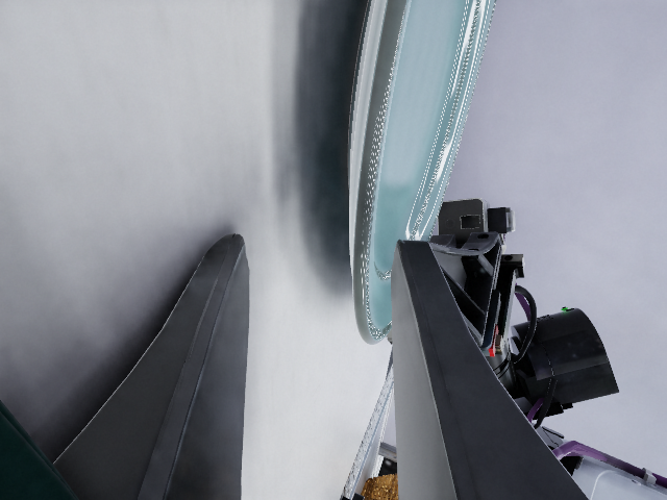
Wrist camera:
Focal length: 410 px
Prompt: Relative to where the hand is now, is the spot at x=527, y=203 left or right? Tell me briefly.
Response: Looks like right.

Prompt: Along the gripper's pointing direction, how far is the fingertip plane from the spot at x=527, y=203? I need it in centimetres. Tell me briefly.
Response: 28 cm forward.

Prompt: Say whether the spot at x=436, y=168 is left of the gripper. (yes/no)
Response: No.

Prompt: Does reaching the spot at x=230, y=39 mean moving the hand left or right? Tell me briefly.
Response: Easy: left.

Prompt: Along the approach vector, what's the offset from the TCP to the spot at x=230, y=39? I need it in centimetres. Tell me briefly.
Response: 1 cm in the pointing direction.

